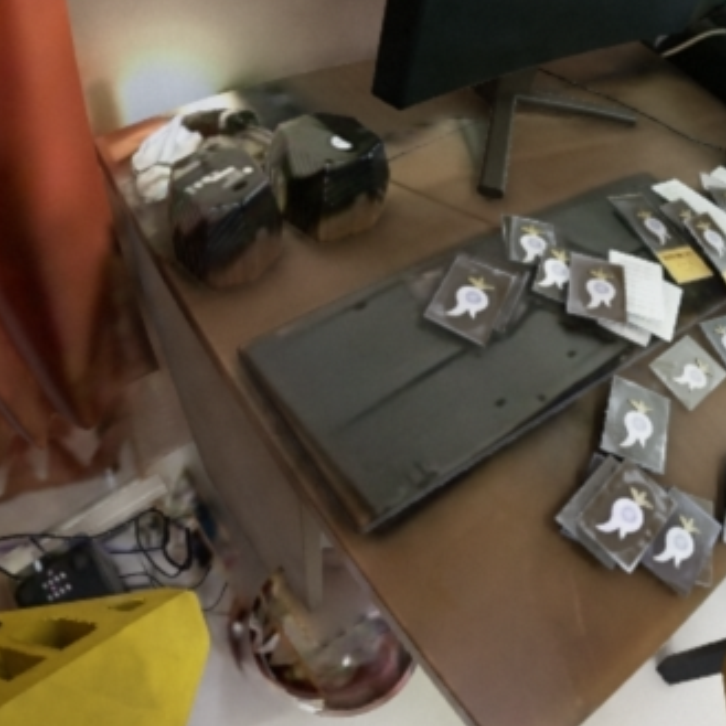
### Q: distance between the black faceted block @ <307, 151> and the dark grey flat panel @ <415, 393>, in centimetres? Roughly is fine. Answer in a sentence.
Measured in 3D, the distance from the black faceted block @ <307, 151> to the dark grey flat panel @ <415, 393> is 17 centimetres.

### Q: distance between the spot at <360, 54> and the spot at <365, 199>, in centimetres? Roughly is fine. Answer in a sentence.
Measured in 3D, the distance from the spot at <360, 54> to the spot at <365, 199> is 36 centimetres.

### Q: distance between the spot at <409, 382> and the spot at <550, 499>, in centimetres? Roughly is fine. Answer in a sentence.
Measured in 3D, the distance from the spot at <409, 382> to the spot at <550, 499> is 10 centimetres.

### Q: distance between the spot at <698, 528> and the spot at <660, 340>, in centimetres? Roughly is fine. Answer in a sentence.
Measured in 3D, the distance from the spot at <698, 528> to the spot at <660, 340> is 13 centimetres.

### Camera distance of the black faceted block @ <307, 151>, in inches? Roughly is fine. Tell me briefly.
The depth of the black faceted block @ <307, 151> is 15 inches.

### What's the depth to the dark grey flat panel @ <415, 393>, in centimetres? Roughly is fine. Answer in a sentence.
Seen from the camera, the dark grey flat panel @ <415, 393> lies at a depth of 32 centimetres.

